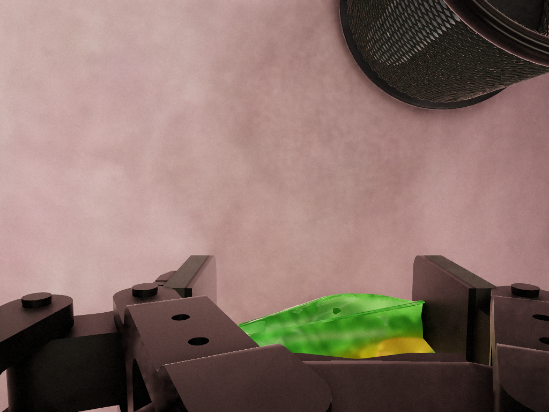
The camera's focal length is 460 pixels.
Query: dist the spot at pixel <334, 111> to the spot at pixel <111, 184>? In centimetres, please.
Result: 9.9 cm
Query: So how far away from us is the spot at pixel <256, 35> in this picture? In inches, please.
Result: 7.4 in
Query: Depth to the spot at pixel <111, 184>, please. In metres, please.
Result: 0.192 m
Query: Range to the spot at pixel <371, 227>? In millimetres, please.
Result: 195 mm
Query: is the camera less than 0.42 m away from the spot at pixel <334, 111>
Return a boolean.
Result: True
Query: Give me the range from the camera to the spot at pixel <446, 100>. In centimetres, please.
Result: 18.1 cm
